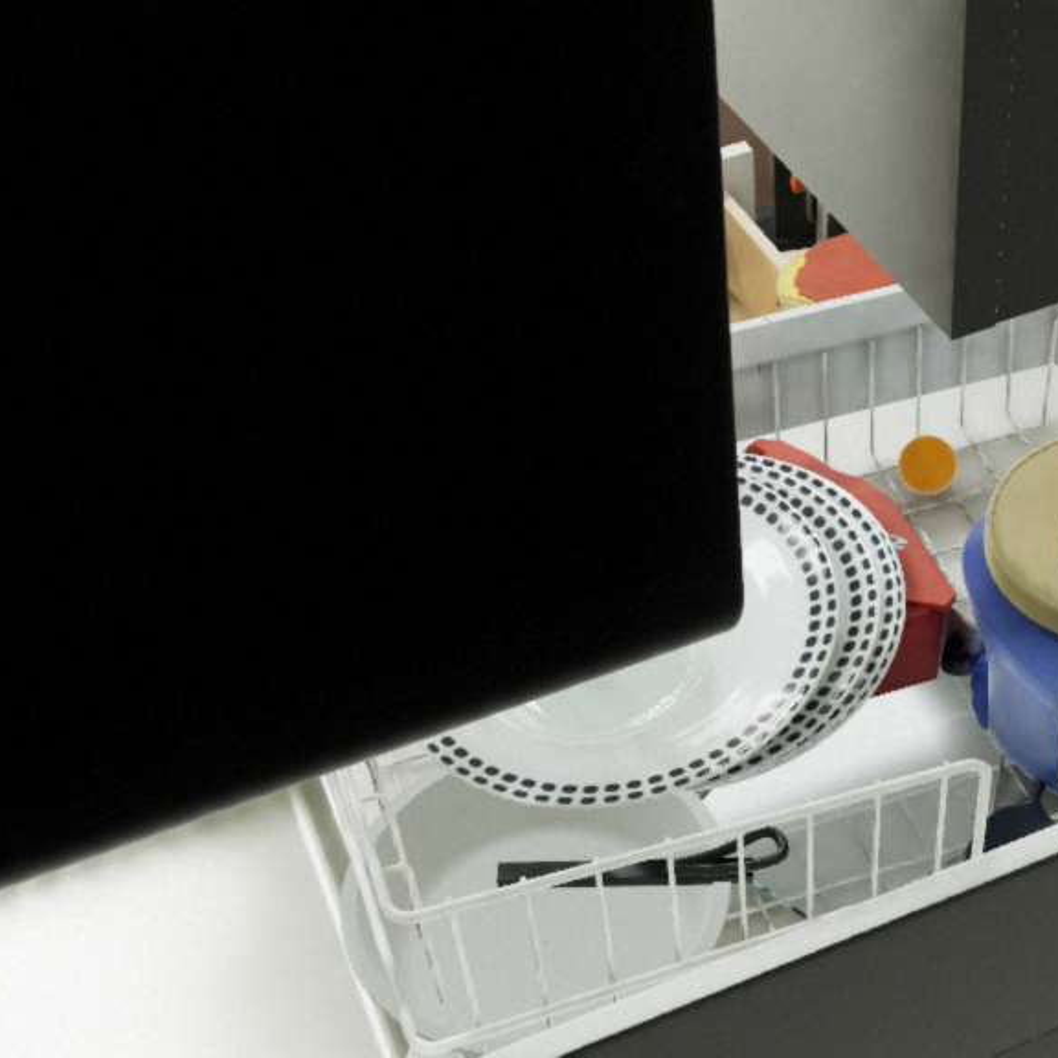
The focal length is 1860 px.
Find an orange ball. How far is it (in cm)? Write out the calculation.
Position in the image: (924, 471)
Endpoints: (927, 435), (927, 494)
Span in the image = 494 - 435 = 59 px
Real span ≈ 3.9 cm
Distance from the camera = focal length × real span / span in the image = 1860 × 3.9 / 59 = 122.9 cm
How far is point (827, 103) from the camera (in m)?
0.665
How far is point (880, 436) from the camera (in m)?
1.332
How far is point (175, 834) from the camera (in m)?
1.280
